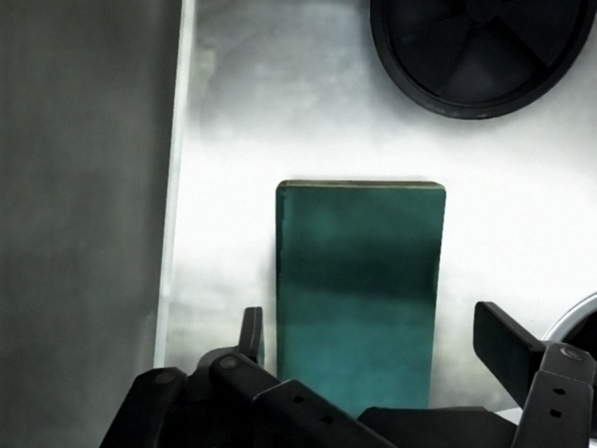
### From the camera, how far is point column 394, row 194?
[1] 5.9 cm [2] 16.4 cm [3] 27.4 cm [4] 9.9 cm
[2] 16.4 cm

### How much distance separates the camera from point column 417, row 201?
[1] 16.5 cm [2] 10.8 cm [3] 25.1 cm [4] 7.1 cm
[1] 16.5 cm

### Is distance camera to point column 342, row 278 smaller than 36 cm?
[1] Yes [2] No
[1] Yes

### How much distance lies between point column 33, row 93 and point column 148, row 169, point to point?
[1] 3.3 cm [2] 4.7 cm [3] 2.3 cm [4] 6.7 cm
[4] 6.7 cm

